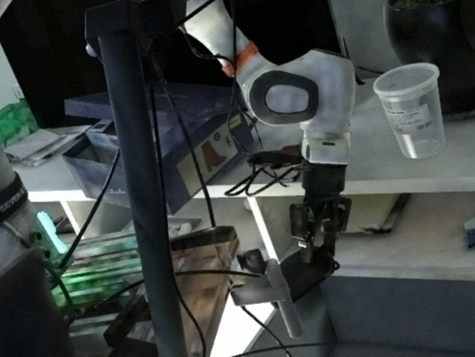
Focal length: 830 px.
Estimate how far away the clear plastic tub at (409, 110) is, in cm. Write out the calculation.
Actual size ≈ 9.0 cm
Edges: (392, 128), (441, 115)
Size in the image = sqrt((441 - 392)^2 + (128 - 115)^2) = 51 px
Depth = focal length * actual size / size in the image = 830 * 9.0 / 51 = 146.5 cm
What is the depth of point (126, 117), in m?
0.750
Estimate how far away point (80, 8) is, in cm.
195.8
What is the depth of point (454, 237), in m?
1.616
